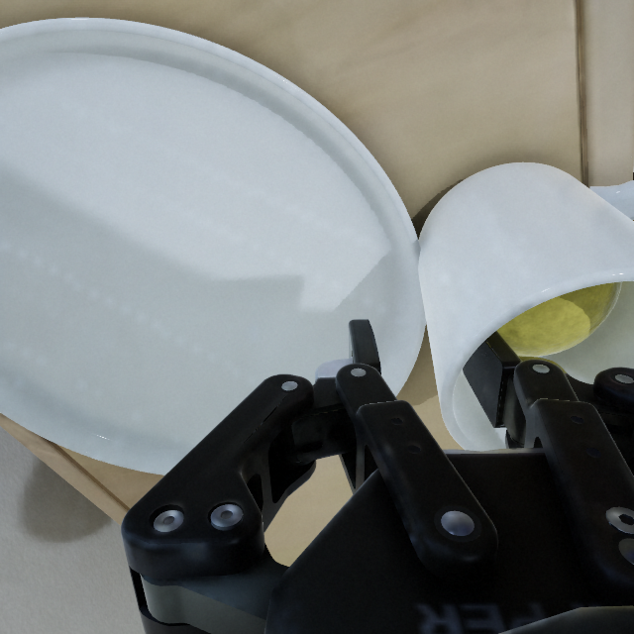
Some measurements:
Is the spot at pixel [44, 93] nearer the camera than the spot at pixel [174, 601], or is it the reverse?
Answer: That would be the spot at pixel [174, 601].
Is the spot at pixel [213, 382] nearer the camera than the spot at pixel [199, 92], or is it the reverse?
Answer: That would be the spot at pixel [199, 92].
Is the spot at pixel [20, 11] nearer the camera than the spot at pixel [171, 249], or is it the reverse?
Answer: That would be the spot at pixel [20, 11].
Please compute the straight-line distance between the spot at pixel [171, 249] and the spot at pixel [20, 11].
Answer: ~10.4cm
